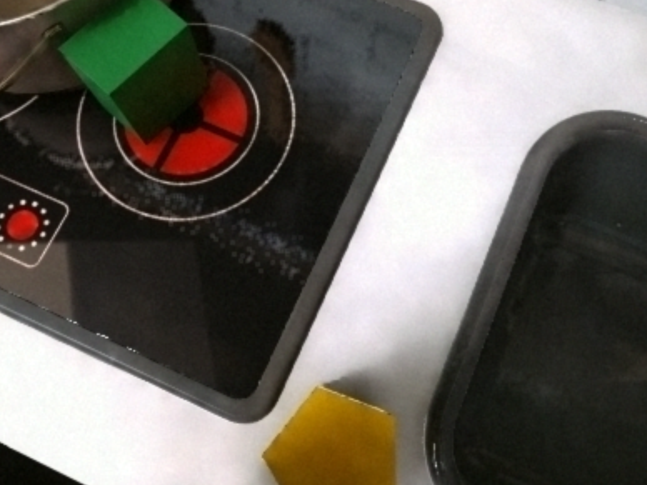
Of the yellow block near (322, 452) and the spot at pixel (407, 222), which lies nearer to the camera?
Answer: the yellow block near (322, 452)
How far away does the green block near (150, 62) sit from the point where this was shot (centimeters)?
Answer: 17.4 cm
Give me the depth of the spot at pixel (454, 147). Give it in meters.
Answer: 0.210 m
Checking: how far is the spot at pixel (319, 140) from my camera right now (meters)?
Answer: 0.207 m
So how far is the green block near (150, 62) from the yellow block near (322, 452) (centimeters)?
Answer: 14.1 cm
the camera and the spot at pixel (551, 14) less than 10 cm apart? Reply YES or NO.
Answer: NO
